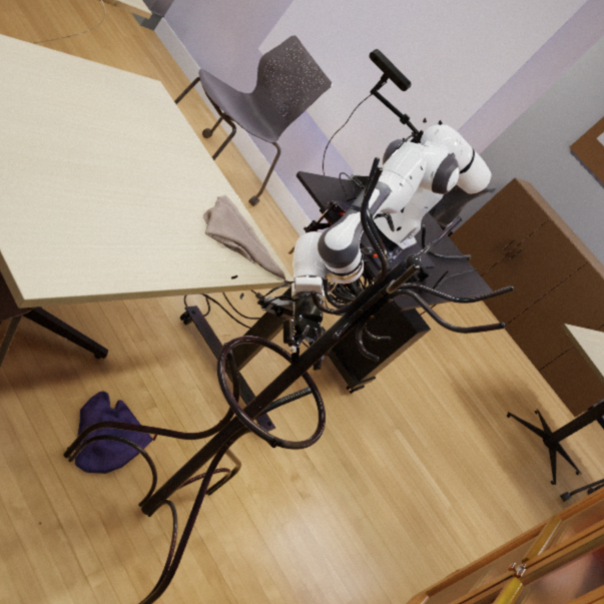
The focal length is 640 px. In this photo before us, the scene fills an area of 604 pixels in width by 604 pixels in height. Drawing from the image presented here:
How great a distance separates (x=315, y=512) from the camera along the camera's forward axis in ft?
7.943

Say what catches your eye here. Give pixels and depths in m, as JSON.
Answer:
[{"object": "dark coat rack", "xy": [237, 428], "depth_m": 1.642}, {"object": "greyish cloth towel", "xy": [233, 230], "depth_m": 1.861}]

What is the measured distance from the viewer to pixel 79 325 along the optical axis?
7.375 ft

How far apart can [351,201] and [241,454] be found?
1.013 metres

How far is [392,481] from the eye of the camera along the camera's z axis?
2.882 metres

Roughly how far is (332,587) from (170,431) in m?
0.938

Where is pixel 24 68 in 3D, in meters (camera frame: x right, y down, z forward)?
(-0.753, -0.634, 1.731)

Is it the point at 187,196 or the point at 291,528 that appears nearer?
the point at 187,196

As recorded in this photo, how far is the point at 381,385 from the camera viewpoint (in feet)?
11.089

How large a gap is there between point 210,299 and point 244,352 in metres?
0.495

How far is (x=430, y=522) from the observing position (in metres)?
2.870

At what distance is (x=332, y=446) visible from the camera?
275.6 centimetres

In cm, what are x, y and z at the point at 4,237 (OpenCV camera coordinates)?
(-60.2, -13.0, 129.0)

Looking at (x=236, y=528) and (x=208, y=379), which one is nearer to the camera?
(x=236, y=528)

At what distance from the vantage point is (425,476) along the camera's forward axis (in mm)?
3089

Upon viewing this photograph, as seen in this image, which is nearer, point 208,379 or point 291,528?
point 291,528

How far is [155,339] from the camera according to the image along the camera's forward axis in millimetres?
2460

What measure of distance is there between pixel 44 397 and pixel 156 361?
19.55 inches
